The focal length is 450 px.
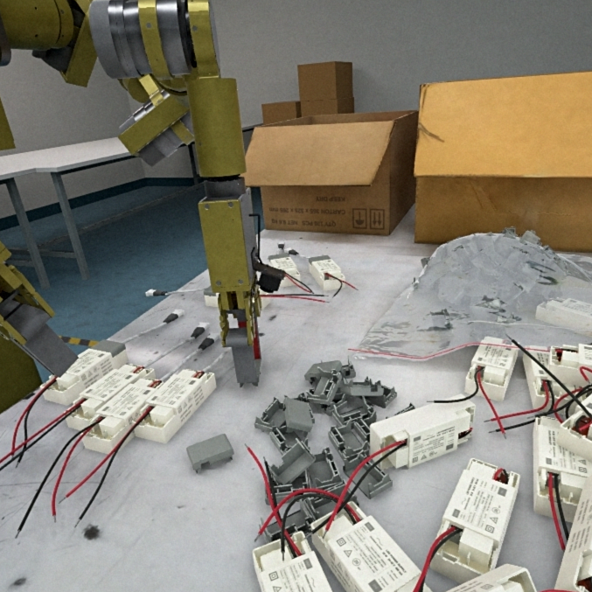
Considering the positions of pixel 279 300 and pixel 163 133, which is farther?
pixel 279 300

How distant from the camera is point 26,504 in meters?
0.41

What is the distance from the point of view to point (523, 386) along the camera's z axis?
1.659 feet

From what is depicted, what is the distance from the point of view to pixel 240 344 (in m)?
0.48

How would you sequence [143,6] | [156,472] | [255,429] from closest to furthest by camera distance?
[143,6] < [156,472] < [255,429]

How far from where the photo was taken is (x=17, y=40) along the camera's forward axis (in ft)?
2.39

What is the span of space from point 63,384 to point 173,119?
0.40 meters

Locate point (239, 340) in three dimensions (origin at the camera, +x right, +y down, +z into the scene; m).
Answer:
(-0.061, 0.048, 0.484)

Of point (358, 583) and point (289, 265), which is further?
point (289, 265)

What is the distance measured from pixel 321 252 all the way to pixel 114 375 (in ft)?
1.80

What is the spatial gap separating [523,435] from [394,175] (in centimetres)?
72.6

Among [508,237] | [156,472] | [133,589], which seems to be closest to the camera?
[133,589]

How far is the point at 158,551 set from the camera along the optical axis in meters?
0.35

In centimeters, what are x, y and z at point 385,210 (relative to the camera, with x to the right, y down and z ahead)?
(20.2, -19.4, 102.8)

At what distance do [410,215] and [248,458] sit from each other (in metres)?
0.91

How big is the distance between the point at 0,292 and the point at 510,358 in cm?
49.4

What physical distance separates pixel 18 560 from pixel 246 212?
361mm

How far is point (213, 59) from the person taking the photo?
16.44 inches

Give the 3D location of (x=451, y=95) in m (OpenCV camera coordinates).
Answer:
(0.282, -0.363, 0.826)

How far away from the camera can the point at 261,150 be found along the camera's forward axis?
103.3cm

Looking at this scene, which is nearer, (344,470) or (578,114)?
(344,470)

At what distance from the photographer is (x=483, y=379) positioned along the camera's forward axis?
1.652ft

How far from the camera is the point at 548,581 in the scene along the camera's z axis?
0.31 meters
